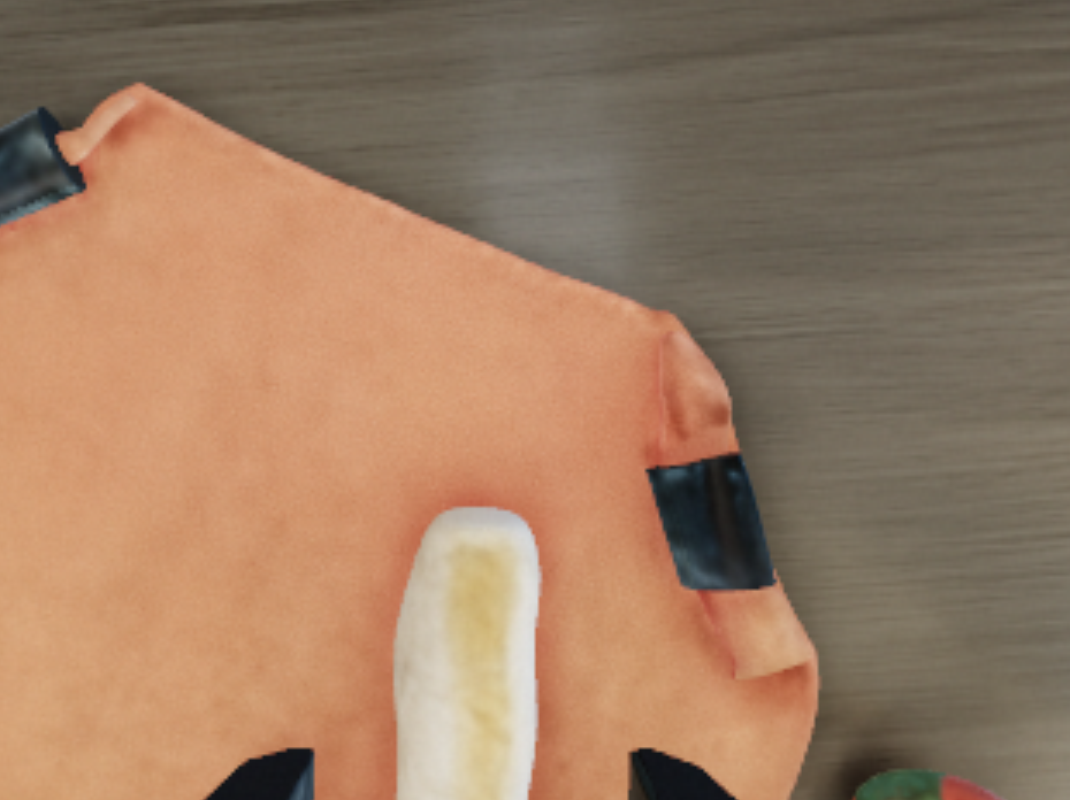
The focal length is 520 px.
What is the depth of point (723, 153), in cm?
14.5
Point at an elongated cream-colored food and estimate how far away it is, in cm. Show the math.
Location: (467, 777)
Edges: (396, 713), (534, 713)
Apparent span = 534 - 396 = 138 px
Real span ~ 3.1 cm
Depth = focal length * real span / apparent span = 520 * 3.1 / 138 = 11.7 cm
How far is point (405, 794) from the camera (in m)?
0.11
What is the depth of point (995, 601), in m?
0.14
